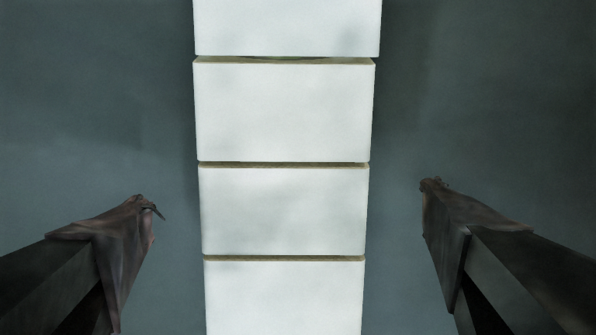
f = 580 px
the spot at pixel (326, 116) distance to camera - 12.3 centimetres
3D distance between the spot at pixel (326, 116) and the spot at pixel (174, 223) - 7.1 centimetres
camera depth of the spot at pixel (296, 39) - 11.7 centimetres
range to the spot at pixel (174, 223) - 17.2 centimetres
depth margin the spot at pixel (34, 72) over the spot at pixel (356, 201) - 2.7 centimetres
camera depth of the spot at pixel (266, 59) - 12.4 centimetres
